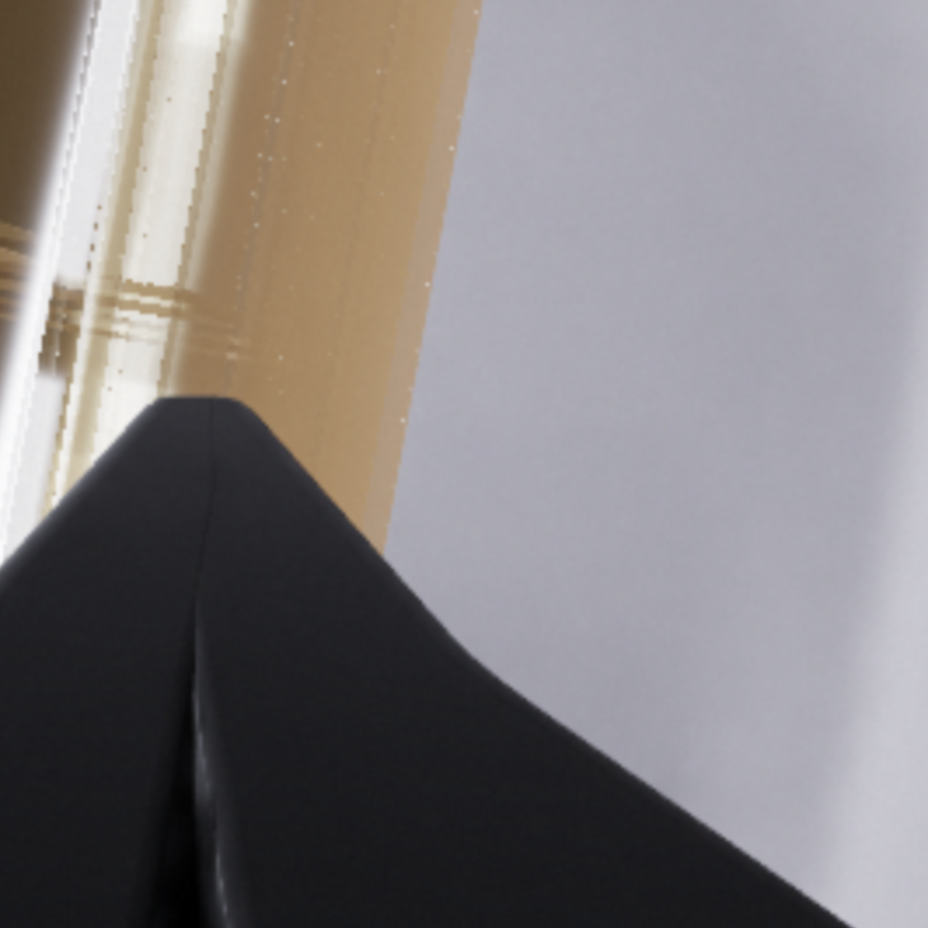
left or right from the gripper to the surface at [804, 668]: Right.
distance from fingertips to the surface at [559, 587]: 101 millimetres.
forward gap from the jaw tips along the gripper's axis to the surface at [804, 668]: 62 millimetres.
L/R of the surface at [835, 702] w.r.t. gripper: Right.
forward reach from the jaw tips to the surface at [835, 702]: 59 millimetres.
